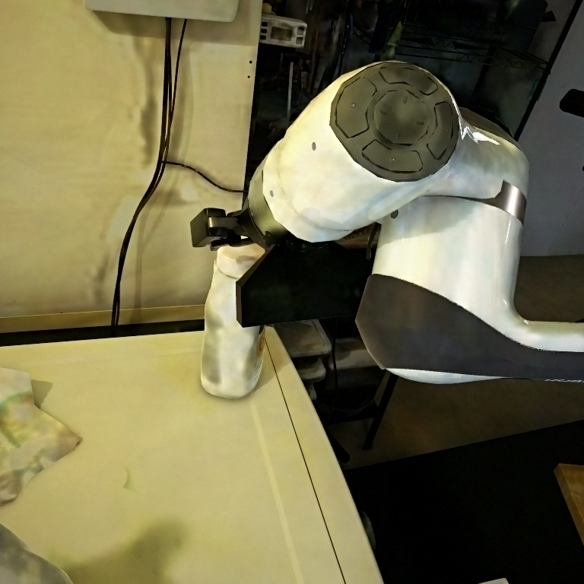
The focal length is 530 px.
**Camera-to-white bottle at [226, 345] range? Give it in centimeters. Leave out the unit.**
71.5

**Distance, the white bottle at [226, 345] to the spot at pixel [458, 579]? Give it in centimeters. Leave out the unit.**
133.7

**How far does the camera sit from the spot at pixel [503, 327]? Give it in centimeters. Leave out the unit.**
32.5

